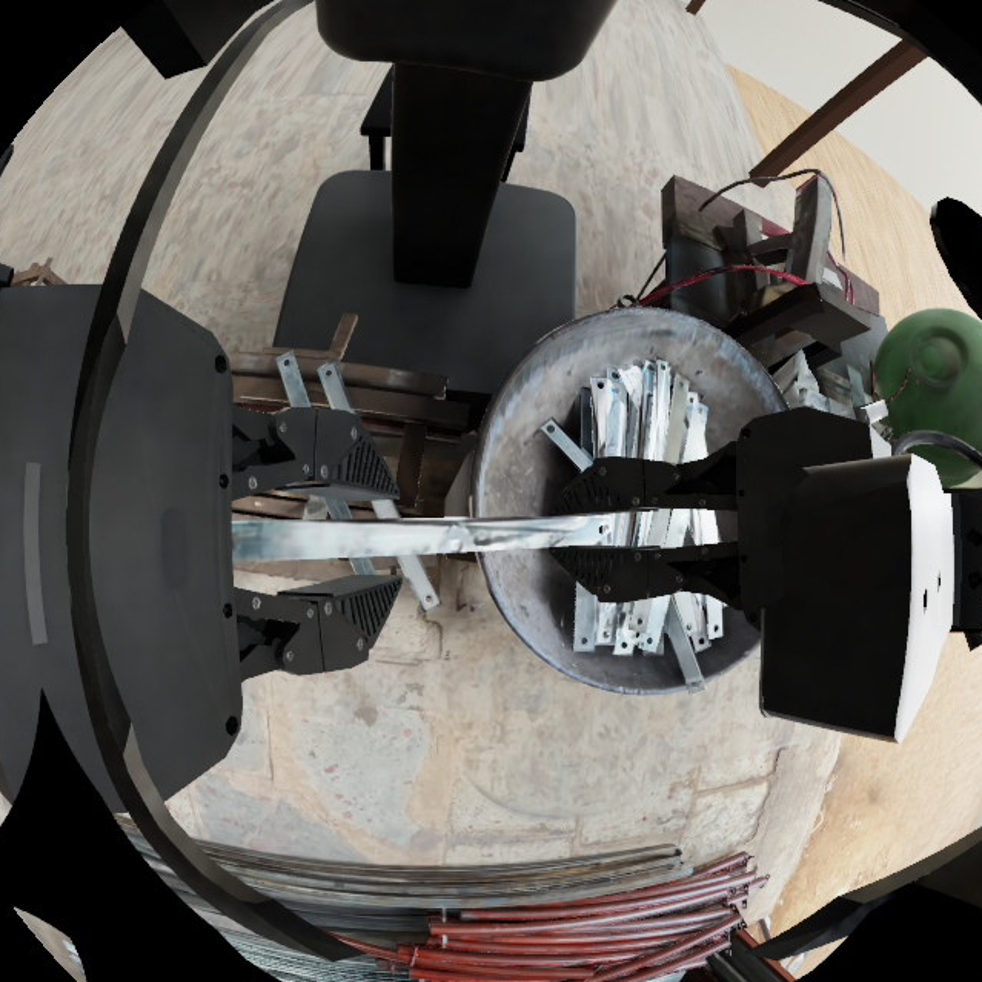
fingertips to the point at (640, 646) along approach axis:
16.7 centimeters
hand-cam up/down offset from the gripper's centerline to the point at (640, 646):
9.5 centimeters down
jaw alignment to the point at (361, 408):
8.5 centimeters left, then 11.1 centimeters up
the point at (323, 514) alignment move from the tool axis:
11.5 centimeters left, then 1.7 centimeters up
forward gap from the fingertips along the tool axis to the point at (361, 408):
15.2 centimeters
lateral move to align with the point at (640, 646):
15.5 centimeters right
